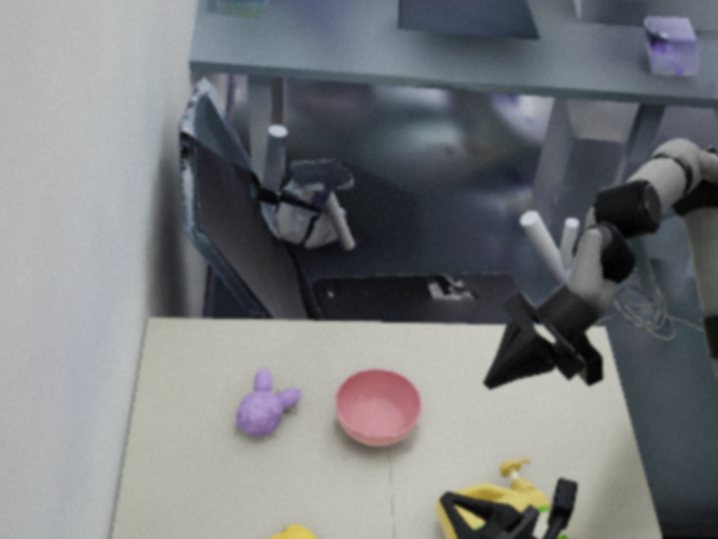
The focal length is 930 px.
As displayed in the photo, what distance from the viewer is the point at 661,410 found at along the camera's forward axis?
2.45 m

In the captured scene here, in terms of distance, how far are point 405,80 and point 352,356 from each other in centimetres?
85.2

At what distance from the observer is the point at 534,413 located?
58.28 inches

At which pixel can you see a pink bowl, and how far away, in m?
[370,420], 1.450 m

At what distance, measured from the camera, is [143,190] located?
5.134 feet

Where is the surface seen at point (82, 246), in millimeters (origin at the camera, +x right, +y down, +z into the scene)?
(-327, -27, 1140)

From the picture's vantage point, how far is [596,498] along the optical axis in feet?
4.50

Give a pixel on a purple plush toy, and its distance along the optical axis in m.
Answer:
(266, 415), 1.400 m

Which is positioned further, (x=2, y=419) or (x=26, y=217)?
(x=26, y=217)

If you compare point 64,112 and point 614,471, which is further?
point 614,471

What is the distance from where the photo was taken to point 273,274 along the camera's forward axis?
6.181 feet

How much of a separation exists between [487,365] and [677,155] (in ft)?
1.71

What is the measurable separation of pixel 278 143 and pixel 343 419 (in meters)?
0.78

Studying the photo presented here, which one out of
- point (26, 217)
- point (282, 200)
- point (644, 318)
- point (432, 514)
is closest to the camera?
point (26, 217)

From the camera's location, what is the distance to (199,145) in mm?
1696

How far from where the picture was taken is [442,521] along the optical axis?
50.79 inches

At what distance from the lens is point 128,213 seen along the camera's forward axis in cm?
143.9

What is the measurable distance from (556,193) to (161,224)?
4.495 ft

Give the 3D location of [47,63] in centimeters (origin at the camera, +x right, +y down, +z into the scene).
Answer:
(-31.4, -20.7, 99.0)
